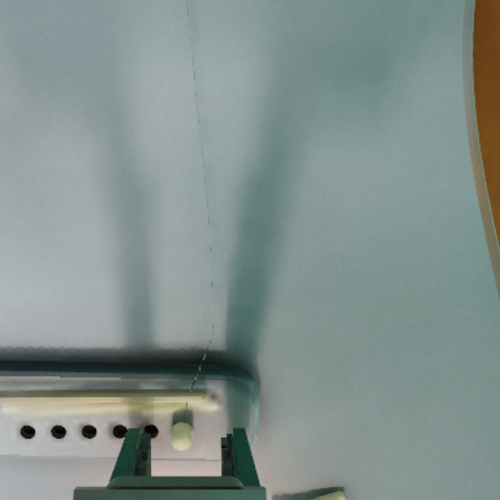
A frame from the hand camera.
Q1. With respect to the gripper, is the point at x=386, y=449 located on the left or on the right? Format: JSON
A1. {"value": "right"}

Q2. Sideways distance, fingertips to the point at x=440, y=78 (centimeters)? Format: JSON Count left as positive.
A2. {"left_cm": -8.0}

Q3. In end-effector terms, how much left/right and up/down until the tool tip points at the point at x=366, y=90 (centimeters)? Format: JSON Use signs: + is left and down.
A3. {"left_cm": -5.7, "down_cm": -11.9}

Q4. How far ahead of the fingertips, along the approach axis, is the point at x=440, y=78 (centimeters)? Format: JSON
A4. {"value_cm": 1.8}

Q5. Looking at the wrist feed, should the fingers be moved up or down to point at the point at x=440, y=78? Format: JSON
A5. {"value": "up"}

